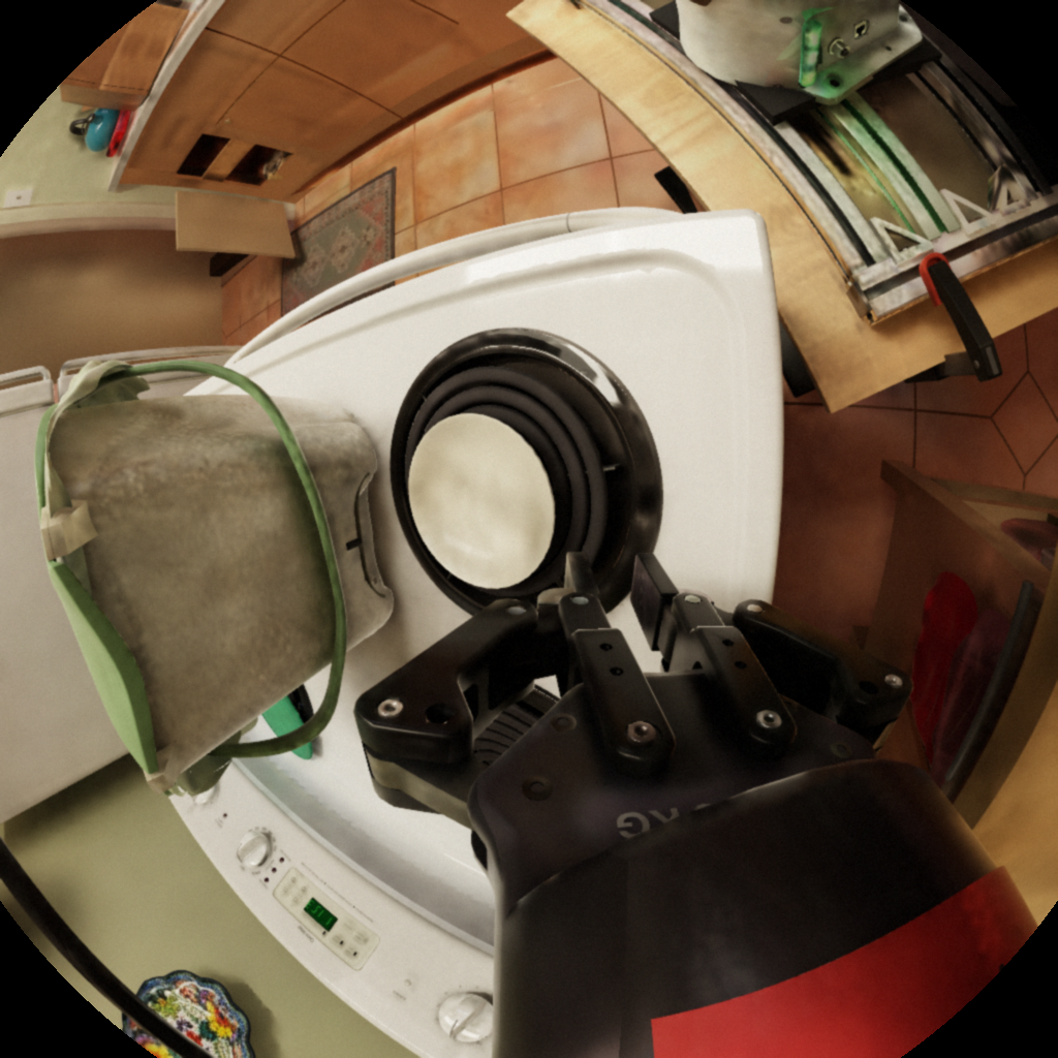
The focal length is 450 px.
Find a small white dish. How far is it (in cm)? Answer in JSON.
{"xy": [495, 519], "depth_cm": 26.0}
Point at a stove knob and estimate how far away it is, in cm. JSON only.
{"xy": [457, 1016], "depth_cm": 20.4}
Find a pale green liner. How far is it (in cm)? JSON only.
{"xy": [55, 489], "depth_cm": 11.3}
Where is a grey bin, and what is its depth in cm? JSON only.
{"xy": [188, 589], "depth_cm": 19.2}
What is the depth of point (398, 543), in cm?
33.0
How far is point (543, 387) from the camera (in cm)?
22.5
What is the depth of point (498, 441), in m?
0.238
